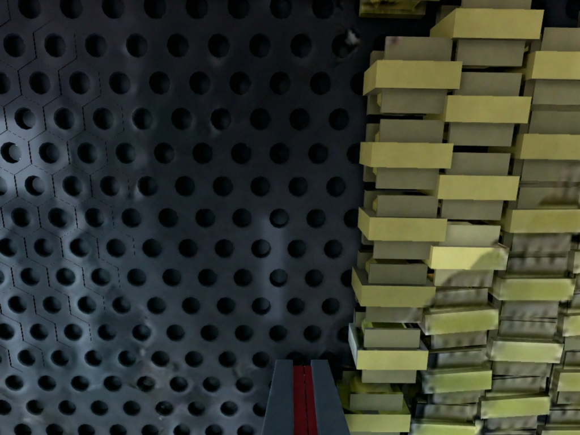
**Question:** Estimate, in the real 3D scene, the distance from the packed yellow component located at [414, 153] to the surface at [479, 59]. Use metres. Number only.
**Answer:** 0.023

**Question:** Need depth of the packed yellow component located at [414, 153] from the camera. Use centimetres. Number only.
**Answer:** 7.5

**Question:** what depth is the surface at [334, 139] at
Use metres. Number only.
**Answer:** 0.088

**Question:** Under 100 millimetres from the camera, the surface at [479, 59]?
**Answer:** yes

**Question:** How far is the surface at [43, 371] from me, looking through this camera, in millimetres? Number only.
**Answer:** 103

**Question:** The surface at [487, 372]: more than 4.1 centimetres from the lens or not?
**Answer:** yes

